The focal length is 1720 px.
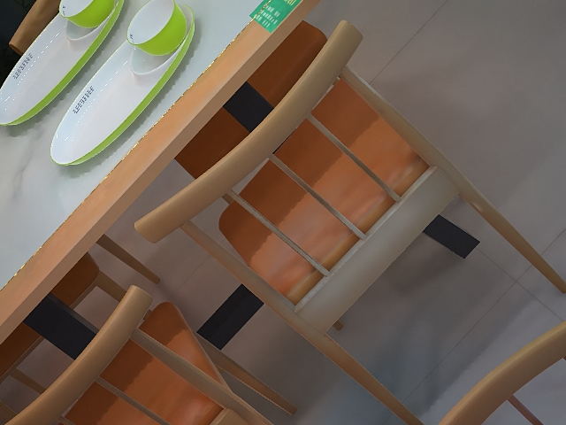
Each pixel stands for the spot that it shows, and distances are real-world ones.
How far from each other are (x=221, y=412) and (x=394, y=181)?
0.513 metres

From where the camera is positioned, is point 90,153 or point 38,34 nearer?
point 90,153

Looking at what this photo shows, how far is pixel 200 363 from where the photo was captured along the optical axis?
312.2 cm

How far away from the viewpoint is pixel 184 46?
3.085 m

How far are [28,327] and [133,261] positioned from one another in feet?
1.898

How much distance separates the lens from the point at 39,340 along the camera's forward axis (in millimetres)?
3556

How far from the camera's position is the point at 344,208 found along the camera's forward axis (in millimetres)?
3112

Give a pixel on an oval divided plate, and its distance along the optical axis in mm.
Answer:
(110, 87), 3210 mm

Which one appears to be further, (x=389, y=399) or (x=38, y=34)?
(x=38, y=34)

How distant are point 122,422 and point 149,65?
659mm

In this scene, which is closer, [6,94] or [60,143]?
[60,143]

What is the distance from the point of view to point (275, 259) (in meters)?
3.163

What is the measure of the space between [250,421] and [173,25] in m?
0.721

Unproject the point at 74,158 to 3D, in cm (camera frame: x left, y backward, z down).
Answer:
(38.1, -314.5, -9.8)

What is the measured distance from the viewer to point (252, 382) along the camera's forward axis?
345.2cm

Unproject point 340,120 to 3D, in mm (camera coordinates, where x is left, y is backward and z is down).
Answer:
(-109, -3285, -175)

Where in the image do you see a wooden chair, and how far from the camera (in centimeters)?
[136,375], 323.1 centimeters

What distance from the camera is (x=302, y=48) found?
11.400 ft

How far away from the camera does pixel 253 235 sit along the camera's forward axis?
3.264m
